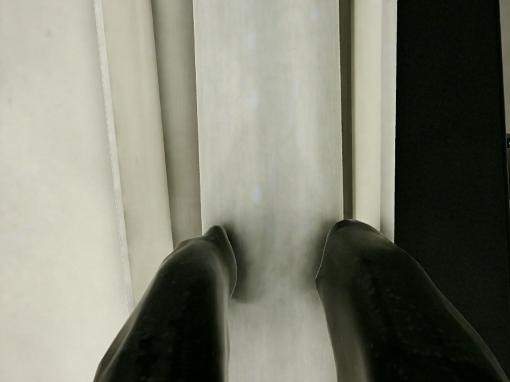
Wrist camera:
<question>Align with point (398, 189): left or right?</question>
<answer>Hmm, right.</answer>
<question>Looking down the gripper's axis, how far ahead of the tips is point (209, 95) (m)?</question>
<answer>I'd say 0.013 meters.</answer>
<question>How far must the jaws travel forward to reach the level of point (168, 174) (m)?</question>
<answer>0.036 meters from the fingertips.</answer>
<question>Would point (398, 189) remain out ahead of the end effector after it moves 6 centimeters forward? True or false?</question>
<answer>False.</answer>
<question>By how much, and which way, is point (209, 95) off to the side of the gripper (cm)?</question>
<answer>Looks like 1.3 centimeters left.</answer>
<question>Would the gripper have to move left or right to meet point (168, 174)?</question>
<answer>Confirmed: left.</answer>
